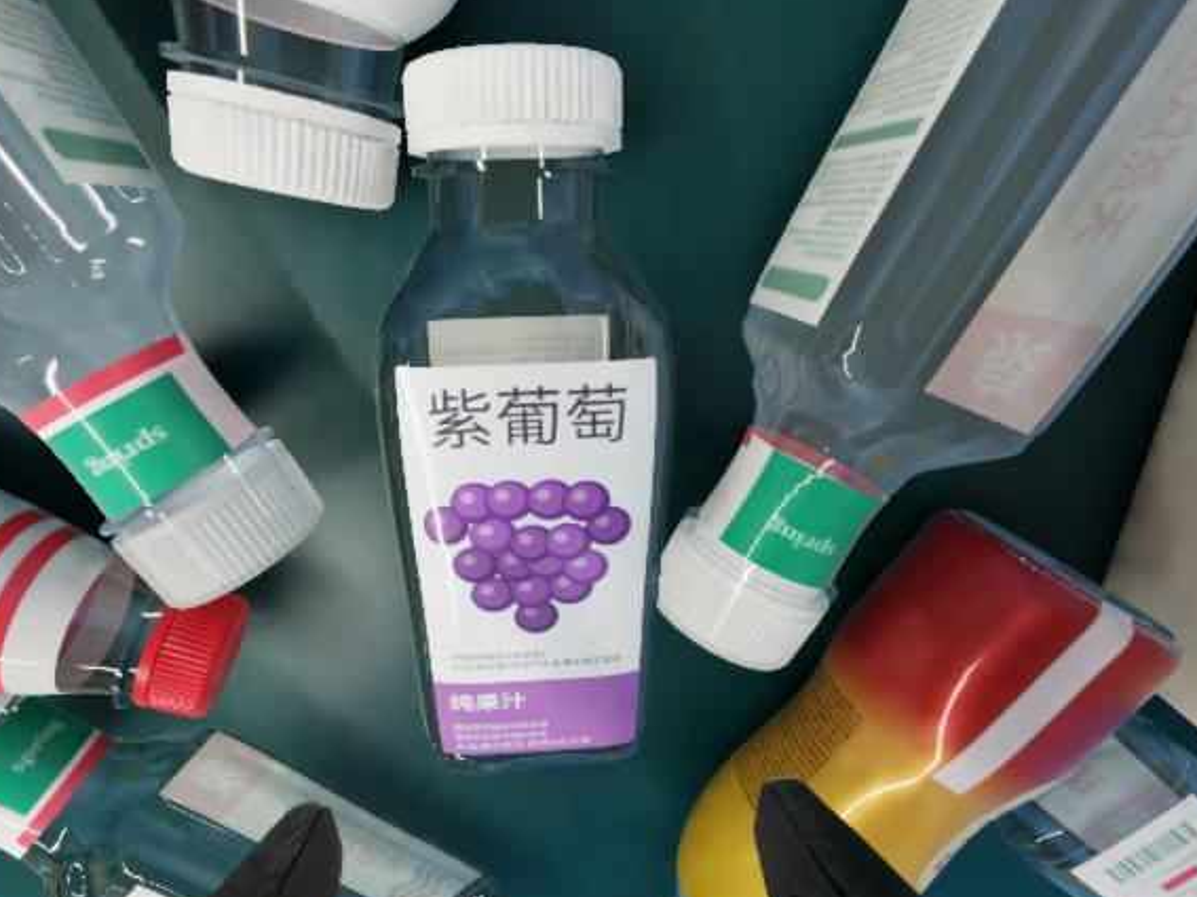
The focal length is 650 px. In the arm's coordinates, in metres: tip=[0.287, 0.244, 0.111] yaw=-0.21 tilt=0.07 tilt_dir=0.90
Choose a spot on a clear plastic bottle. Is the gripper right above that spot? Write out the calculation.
Clear plastic bottle: pixel (1160, 49)
Where the gripper would land: (538, 634)
Gap right in the image: about 0.100 m
Gap up in the image: about 0.098 m
Image right, in the arm's axes = (cos(yaw), sin(yaw)) = (cos(-0.21), sin(-0.21)) = (0.978, -0.208)
Image up, in the arm's axes = (-sin(yaw), cos(yaw)) = (0.208, 0.978)
Move = gap right * image right + gap up * image up = 0.100 * (0.978, -0.208) + 0.098 * (0.208, 0.978) = (0.118, 0.075) m
New position = tip + move = (0.287, 0.244) + (0.118, 0.075) = (0.405, 0.319) m
Distance to move = sqrt(0.118^2 + 0.075^2) = 0.140 m
Lined up (within 0.02 m)? 0.140 >= 0.02, so no
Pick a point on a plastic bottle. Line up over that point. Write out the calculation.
Plastic bottle: pixel (533, 454)
Where the gripper would land: (538, 634)
Gap right in the image: about 0.001 m
Gap up in the image: about 0.040 m
Image right, in the arm's axes = (cos(yaw), sin(yaw)) = (cos(-0.21), sin(-0.21)) = (0.978, -0.208)
Image up, in the arm's axes = (-sin(yaw), cos(yaw)) = (0.208, 0.978)
Move = gap right * image right + gap up * image up = 0.001 * (0.978, -0.208) + 0.040 * (0.208, 0.978) = (0.009, 0.039) m
New position = tip + move = (0.287, 0.244) + (0.009, 0.039) = (0.296, 0.283) m
Distance to move = sqrt(0.009^2 + 0.039^2) = 0.040 m
Lined up already (within 0.02 m)? 0.040 >= 0.02, so no
